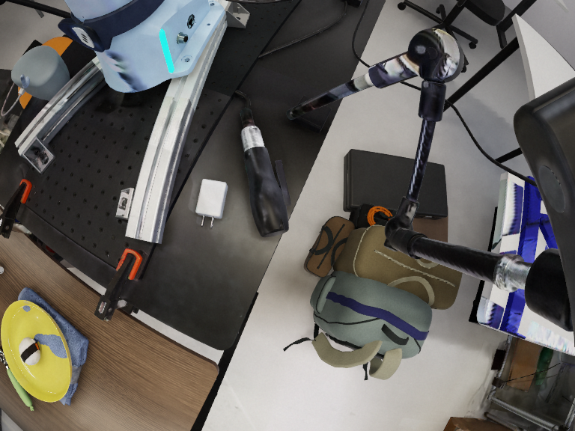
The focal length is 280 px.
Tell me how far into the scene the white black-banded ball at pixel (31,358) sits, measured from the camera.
roughly 27.9cm
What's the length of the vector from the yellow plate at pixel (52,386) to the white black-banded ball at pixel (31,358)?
roughly 6.8cm
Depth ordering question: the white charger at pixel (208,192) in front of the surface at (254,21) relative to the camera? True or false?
true
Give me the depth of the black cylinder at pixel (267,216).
roughly 34.1cm
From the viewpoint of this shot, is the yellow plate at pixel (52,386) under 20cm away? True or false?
false
